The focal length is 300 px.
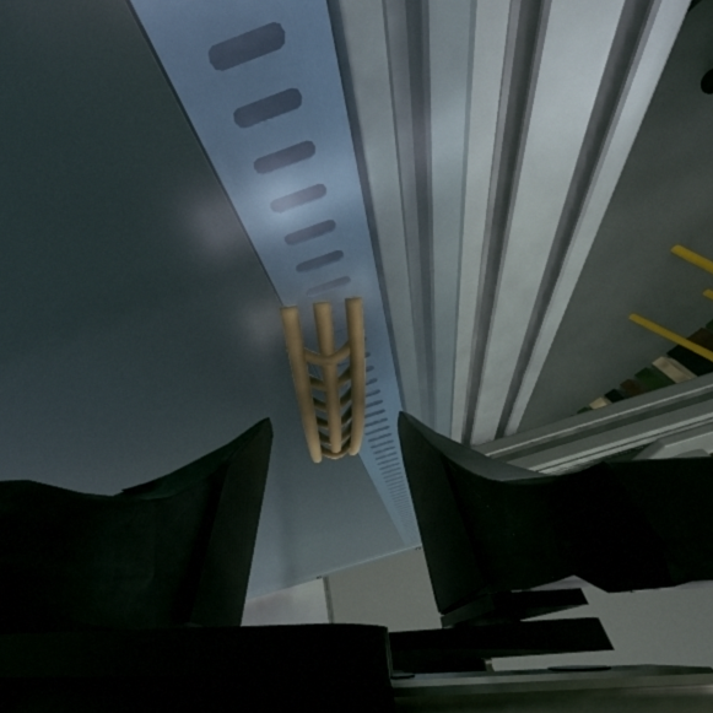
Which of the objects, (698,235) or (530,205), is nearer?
(530,205)

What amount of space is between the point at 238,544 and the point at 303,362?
6.6 cm

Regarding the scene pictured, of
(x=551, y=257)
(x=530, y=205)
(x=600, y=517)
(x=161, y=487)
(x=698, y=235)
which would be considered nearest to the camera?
(x=600, y=517)

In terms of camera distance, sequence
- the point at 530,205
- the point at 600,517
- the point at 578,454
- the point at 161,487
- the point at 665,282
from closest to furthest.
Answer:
the point at 600,517, the point at 161,487, the point at 530,205, the point at 578,454, the point at 665,282

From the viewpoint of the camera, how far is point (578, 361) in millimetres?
1711

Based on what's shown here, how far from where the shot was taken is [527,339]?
0.181 meters

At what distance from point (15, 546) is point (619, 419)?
33.8 centimetres

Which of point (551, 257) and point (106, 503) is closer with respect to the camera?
point (106, 503)

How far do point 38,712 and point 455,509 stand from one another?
8.0cm

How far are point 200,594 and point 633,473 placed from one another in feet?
0.288

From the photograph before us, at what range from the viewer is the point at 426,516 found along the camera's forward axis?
10.9cm

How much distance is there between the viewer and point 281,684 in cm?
2.2

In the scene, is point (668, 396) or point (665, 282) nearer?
point (668, 396)

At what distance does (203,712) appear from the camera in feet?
0.067

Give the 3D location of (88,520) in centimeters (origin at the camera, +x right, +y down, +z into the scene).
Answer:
(-3.8, 2.4, 4.0)

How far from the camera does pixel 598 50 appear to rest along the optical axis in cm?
8.5

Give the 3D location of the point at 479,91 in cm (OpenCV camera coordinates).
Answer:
(3.3, -7.1, 8.4)

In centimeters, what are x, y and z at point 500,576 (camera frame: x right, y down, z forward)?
(3.0, 4.7, 6.2)

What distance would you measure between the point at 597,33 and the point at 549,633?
14.3 centimetres

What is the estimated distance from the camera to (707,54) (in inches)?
31.72

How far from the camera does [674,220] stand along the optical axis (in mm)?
1157

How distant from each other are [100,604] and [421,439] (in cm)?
9.1

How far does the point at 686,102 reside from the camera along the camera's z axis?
87.4 centimetres
